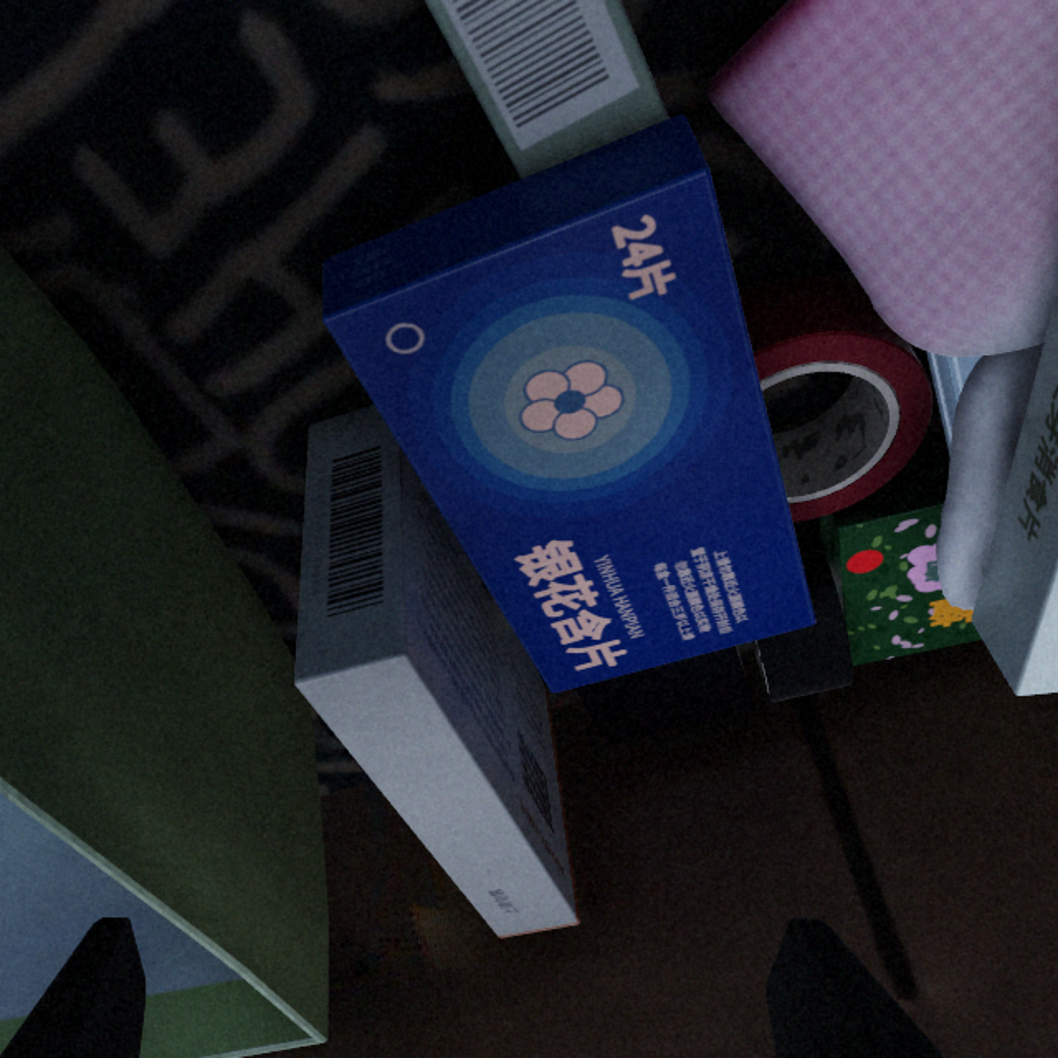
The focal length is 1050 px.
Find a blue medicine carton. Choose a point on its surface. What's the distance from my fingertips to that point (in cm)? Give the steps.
Where the fingertips would meet: pixel (457, 947), depth ≈ 11.1 cm
Blue medicine carton: pixel (536, 448), depth ≈ 16.8 cm
Ahead = object depth - fingertip depth = 16.8 - 11.1 = 5.7 cm
Right of the fingertips ≈ 1.6 cm
Down from the fingertips ≈ -5.7 cm
Distance = √(ahead² + right² + down²) = √(5.7² + 1.6² + (-5.7)²) = 8.2 cm
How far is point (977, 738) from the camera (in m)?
0.237
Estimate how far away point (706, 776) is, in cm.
26.1
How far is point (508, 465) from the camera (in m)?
0.171
